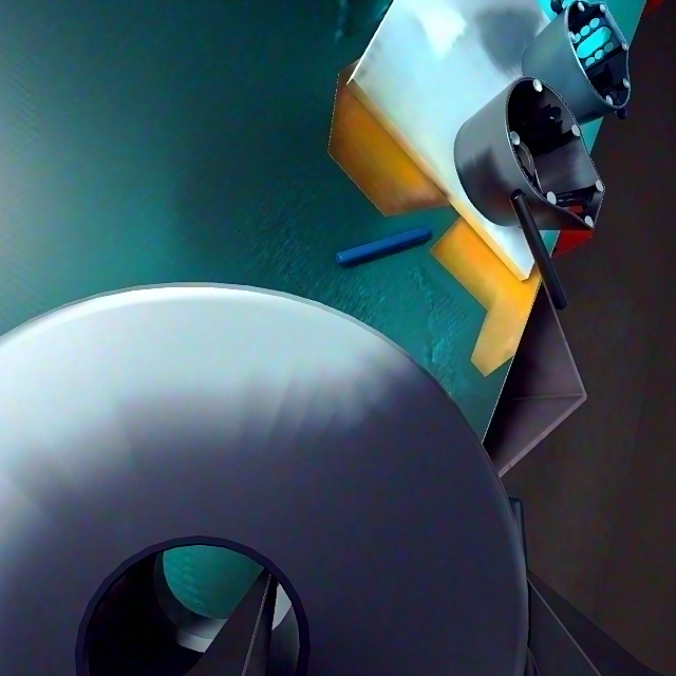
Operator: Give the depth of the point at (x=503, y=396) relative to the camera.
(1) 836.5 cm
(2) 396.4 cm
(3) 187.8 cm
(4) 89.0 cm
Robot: (4)
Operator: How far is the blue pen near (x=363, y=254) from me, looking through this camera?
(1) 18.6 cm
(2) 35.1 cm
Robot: (2)
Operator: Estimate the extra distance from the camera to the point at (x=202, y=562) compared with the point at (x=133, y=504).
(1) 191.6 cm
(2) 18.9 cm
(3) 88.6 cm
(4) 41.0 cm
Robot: (2)
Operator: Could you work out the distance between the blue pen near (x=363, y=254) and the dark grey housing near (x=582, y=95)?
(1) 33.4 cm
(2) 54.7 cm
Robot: (1)
